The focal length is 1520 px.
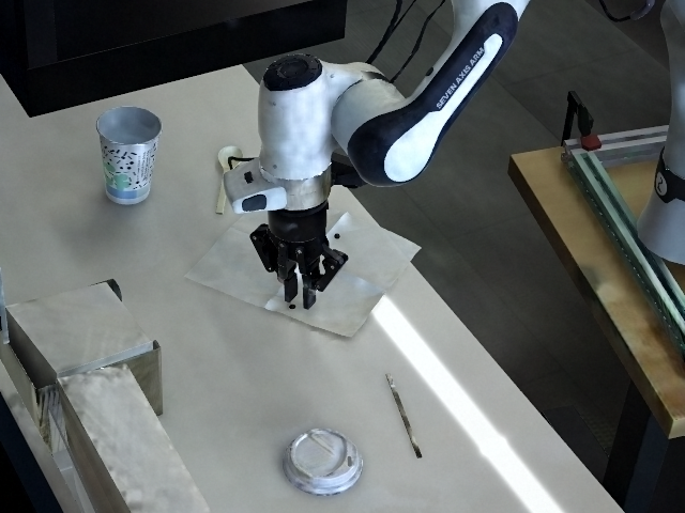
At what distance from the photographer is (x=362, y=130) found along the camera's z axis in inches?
69.23

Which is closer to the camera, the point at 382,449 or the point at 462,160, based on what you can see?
the point at 382,449

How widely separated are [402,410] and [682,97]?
624 mm

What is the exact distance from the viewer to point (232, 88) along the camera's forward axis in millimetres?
2378

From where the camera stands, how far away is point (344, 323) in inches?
78.33

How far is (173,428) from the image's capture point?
6.034 ft

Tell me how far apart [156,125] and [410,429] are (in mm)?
582

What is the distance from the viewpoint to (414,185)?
11.845ft

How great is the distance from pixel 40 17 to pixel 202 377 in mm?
771

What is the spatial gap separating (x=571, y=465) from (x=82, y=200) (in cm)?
78.8

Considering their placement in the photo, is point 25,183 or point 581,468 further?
point 25,183

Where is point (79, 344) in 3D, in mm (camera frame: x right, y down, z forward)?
(-304, 102, 1760)

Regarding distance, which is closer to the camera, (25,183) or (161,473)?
(161,473)

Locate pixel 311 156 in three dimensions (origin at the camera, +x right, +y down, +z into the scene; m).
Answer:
(-0.036, -0.119, 1.814)

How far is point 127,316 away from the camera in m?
1.807

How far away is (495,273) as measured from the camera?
3.393 metres

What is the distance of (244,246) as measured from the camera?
2090mm

